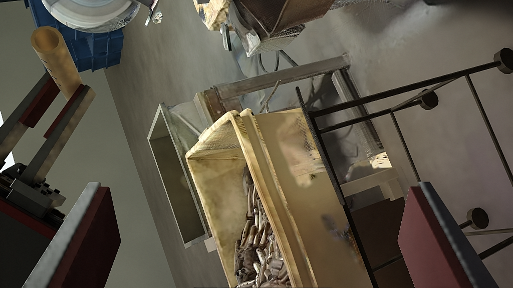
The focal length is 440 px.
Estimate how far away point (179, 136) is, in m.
1.412
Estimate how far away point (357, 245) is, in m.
0.818
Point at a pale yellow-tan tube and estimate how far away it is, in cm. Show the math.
Pixel: (64, 70)
Edge pixels: (46, 68), (70, 53)
Size in pixels = √((70 − 46)² + (68 − 53)²) = 28 px
Actual size ≈ 1.6 cm
Depth = focal length × actual size / size in pixels = 440 × 1.6 / 28 = 25.1 cm
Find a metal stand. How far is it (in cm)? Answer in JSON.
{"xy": [502, 63], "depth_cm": 108.2}
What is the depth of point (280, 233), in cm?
73.1
